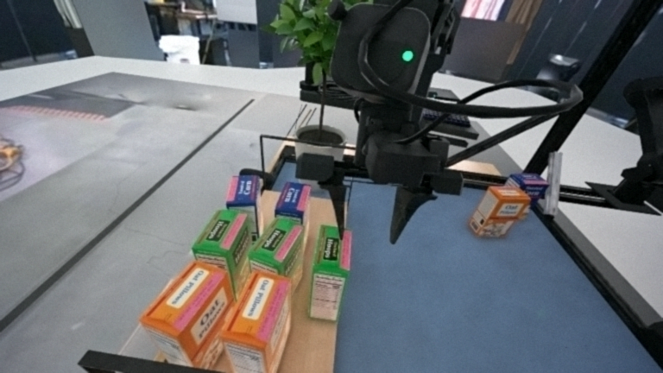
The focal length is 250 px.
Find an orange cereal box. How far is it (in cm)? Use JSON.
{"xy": [261, 346], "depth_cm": 22.8}
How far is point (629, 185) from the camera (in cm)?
74.0
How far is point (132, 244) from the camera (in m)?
1.38
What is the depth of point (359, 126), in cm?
28.4
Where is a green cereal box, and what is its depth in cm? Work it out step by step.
Position in the image: (328, 265)
Opposite edges: (312, 270), (348, 276)
Span in pixels = √((348 - 312)² + (276 - 270)²) = 36 px
Actual span ≈ 4.3 cm
Distance = focal length × actual span / span in pixels = 250 × 4.3 / 36 = 29.9 cm
